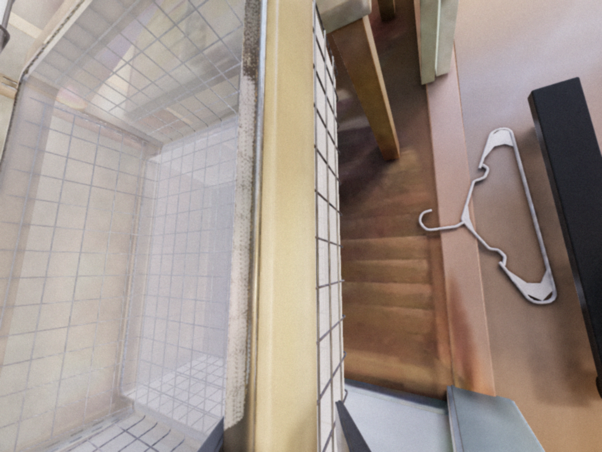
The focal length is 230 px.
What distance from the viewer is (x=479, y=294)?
0.578 m

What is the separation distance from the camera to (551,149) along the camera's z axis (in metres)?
0.484

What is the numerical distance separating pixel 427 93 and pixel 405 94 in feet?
0.217

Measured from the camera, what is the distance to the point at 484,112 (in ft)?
2.091

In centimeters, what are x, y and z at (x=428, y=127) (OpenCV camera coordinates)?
(38.3, -29.5, 69.9)

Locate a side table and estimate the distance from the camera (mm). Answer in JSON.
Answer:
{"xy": [368, 82], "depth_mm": 426}

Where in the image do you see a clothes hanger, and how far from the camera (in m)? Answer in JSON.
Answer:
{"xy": [541, 289], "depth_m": 0.528}

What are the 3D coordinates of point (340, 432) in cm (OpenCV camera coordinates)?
(1.4, 7.3, 8.3)

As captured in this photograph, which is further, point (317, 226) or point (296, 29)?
point (317, 226)

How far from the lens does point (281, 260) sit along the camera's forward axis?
0.265 feet

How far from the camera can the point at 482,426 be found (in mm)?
437

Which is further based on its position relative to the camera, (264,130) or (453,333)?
(453,333)

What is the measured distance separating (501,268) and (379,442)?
0.481 meters

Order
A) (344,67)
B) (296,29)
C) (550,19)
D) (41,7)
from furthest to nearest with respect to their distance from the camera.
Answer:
1. (344,67)
2. (550,19)
3. (41,7)
4. (296,29)

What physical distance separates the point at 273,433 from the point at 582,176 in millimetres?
699

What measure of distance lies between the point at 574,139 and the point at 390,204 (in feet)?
1.266

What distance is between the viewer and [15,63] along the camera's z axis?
0.419 m

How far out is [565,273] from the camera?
1.702 feet

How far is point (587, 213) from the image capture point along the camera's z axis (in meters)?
0.446
